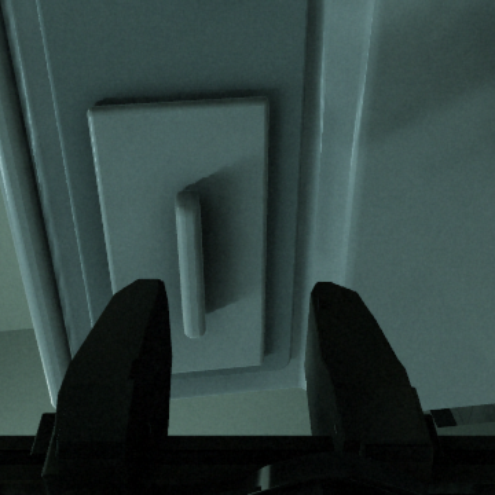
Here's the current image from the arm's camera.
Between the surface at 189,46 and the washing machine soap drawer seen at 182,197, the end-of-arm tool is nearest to the washing machine soap drawer seen at 182,197.
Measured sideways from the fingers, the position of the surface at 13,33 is 6 cm left.
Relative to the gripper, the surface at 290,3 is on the right.
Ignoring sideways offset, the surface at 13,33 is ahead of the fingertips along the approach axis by 5 cm.
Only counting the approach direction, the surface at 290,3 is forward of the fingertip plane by 6 cm.
